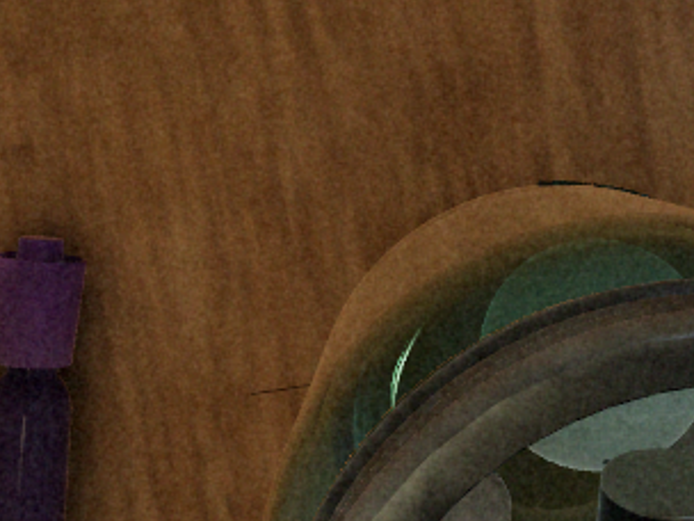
Which is farther away in this picture, the point at <473, 391> or the point at <432, 69>?
point at <432, 69>
Could you check which is nearer to the camera, the point at <174, 387> or the point at <690, 302>?
point at <690, 302>
I want to know how far the point at <138, 149> is from the camera. Give it in centimetres. Number only.
29.5
